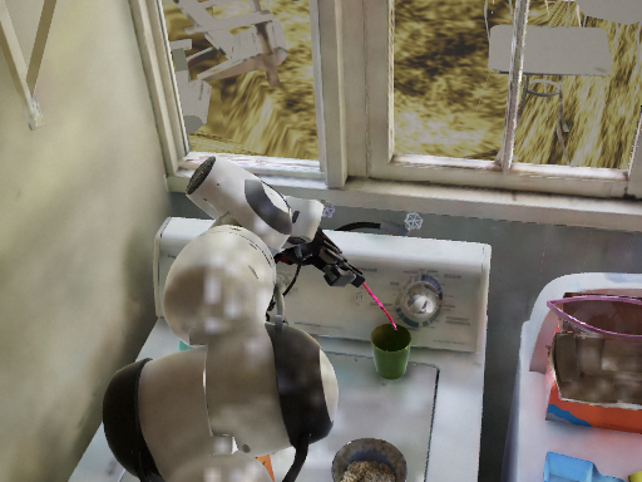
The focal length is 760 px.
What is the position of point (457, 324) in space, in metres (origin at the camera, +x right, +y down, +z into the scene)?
(0.259, 0.159, 1.449)

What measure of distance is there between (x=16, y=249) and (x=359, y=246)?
61.9cm

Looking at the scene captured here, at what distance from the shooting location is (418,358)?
58.28 inches

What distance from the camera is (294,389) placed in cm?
65.8

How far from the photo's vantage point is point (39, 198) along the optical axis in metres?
1.261

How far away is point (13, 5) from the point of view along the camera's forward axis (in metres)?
1.146

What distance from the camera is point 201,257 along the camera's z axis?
73.3 cm

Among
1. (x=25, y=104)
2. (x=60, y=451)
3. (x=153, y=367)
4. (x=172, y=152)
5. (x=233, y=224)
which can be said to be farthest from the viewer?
(x=172, y=152)

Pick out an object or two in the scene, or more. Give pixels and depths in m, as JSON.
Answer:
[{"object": "blue scoop", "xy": [581, 466], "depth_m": 1.237}, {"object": "washer dial", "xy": [415, 298], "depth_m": 1.440}, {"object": "dark grey bowl", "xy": [395, 457], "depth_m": 1.250}, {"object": "green cup", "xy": [394, 363], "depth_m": 1.401}]

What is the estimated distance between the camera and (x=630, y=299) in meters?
1.252

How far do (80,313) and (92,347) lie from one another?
0.090 m

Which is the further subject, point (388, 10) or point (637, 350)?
point (388, 10)

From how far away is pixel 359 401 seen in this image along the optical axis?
1.402m

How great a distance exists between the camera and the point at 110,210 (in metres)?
1.508

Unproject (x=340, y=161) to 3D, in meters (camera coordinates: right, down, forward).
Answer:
(0.041, -0.169, 1.614)

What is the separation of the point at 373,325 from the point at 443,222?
0.303m

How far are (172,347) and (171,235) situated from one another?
22.7 centimetres

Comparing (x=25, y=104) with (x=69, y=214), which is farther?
(x=69, y=214)
